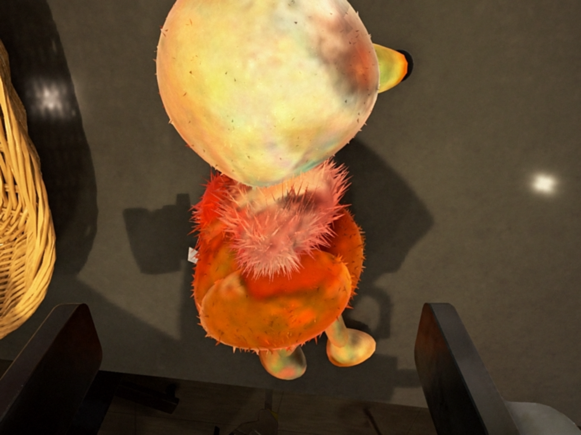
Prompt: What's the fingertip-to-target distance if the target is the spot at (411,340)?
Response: ~204 mm

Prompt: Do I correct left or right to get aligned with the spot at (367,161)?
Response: Right

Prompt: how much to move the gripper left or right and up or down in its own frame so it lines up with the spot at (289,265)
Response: Right by 8 mm; down by 12 mm

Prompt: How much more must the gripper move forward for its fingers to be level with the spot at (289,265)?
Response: ~32 mm

